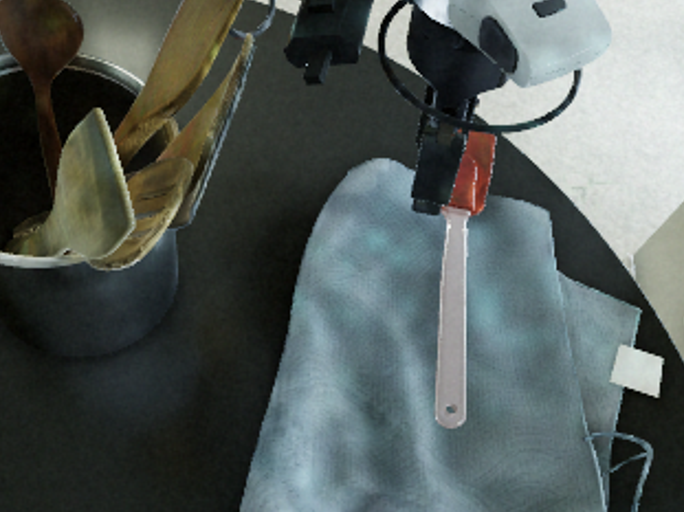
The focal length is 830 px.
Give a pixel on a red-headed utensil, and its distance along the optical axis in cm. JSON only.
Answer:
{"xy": [451, 317], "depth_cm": 57.7}

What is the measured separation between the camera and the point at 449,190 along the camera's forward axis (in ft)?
1.821

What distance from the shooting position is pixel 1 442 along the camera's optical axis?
1.854 ft

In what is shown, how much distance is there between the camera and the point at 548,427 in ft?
1.936

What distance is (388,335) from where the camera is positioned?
61.6 cm

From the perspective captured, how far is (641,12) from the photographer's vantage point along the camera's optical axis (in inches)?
76.55

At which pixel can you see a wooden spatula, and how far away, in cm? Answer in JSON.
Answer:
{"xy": [97, 205], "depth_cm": 38.3}

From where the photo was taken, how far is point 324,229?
0.653 metres

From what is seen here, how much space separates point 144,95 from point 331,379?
232mm

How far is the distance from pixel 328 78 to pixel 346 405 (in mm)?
306

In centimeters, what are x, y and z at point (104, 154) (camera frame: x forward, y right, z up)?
(36.1, -9.8, 4.2)

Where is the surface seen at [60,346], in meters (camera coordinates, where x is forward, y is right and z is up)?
(0.578, -0.188, -0.062)

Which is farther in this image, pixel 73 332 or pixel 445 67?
pixel 73 332

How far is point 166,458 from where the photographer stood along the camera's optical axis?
22.55 inches

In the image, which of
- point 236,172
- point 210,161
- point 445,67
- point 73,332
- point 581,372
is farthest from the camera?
point 236,172

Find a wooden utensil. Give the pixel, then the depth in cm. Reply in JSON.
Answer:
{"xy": [155, 106], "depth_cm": 48.3}

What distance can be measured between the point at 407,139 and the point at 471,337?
7.78 inches

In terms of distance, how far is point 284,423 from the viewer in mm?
563

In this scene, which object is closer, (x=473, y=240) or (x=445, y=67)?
(x=445, y=67)

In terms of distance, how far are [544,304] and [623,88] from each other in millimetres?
1334
